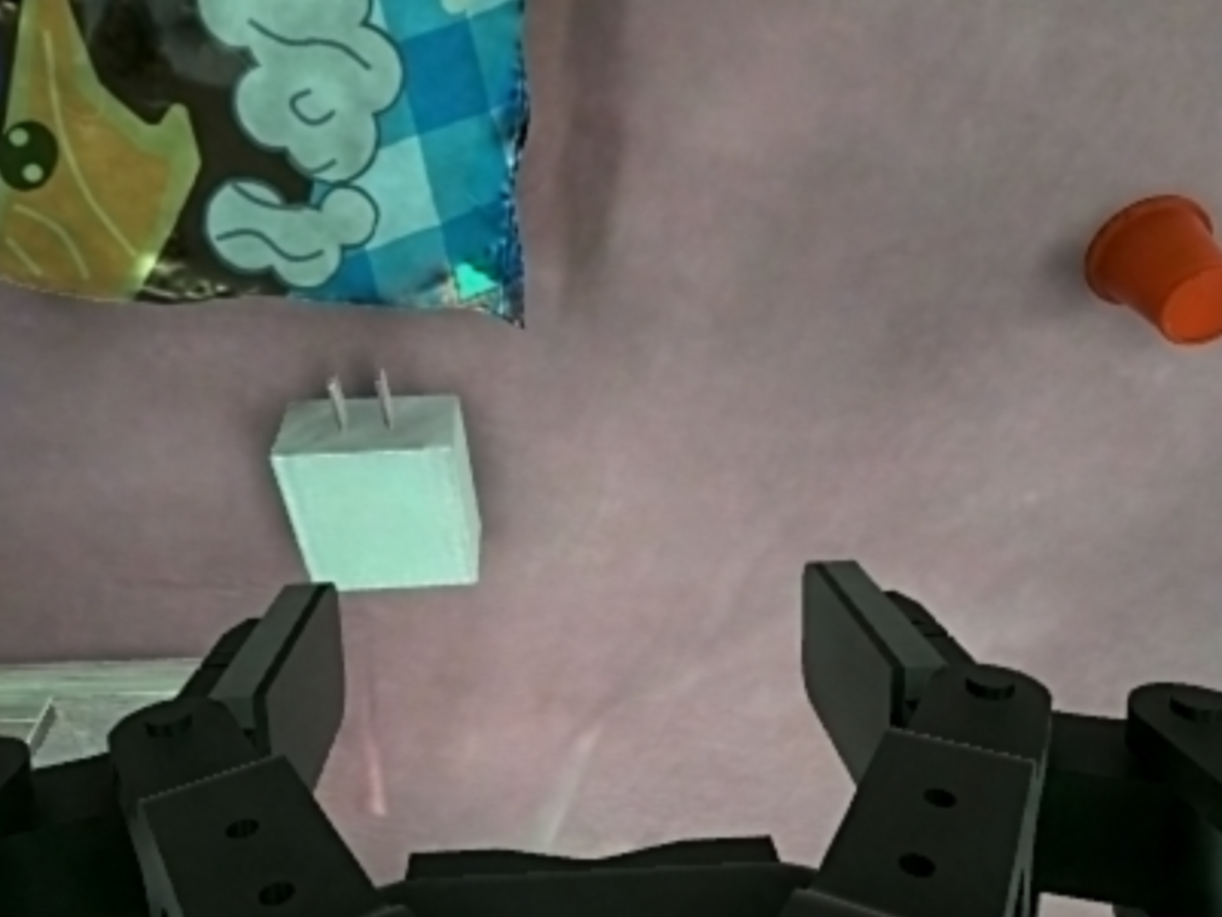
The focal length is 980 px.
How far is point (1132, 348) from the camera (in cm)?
26.9
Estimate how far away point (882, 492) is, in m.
0.298
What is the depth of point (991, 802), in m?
0.076
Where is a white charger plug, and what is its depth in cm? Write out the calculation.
Position in the image: (379, 473)
Endpoints: (280, 484), (471, 474)
Size in the image = √((471 - 280)² + (484 - 474)²) = 191 px
Actual size ≈ 5.1 cm
Distance from the camera = focal length × actual size / size in the image = 980 × 5.1 / 191 = 26.2 cm
